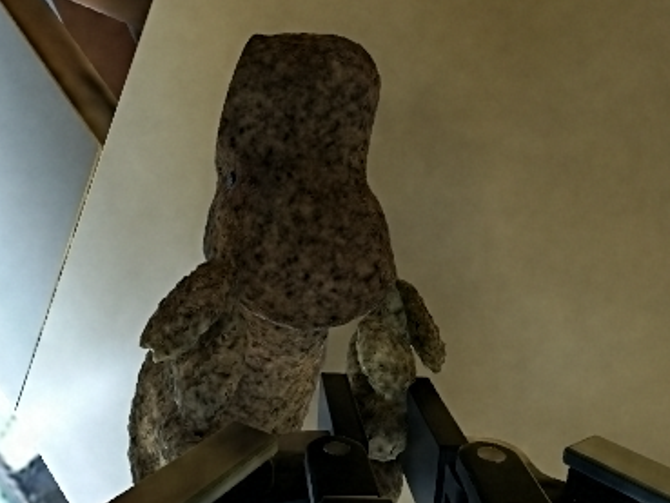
The distance from the camera to the brown stuffed animal at (282, 108) is 15.4 cm.
The camera sees the spot at (583, 256) at a depth of 19.1 cm.
Comparing the spot at (293, 160) and the spot at (197, 186), the more distant object is the spot at (197, 186).
The direct distance between the brown stuffed animal at (282, 108) and the spot at (293, 160) works out to 1.3 cm.
Out of the spot at (109, 157) and the spot at (289, 485), closest to the camera is the spot at (289, 485).
In camera coordinates, the spot at (414, 482) has a depth of 15.0 cm.
The spot at (197, 186) and the spot at (414, 482) are 18.7 cm apart.
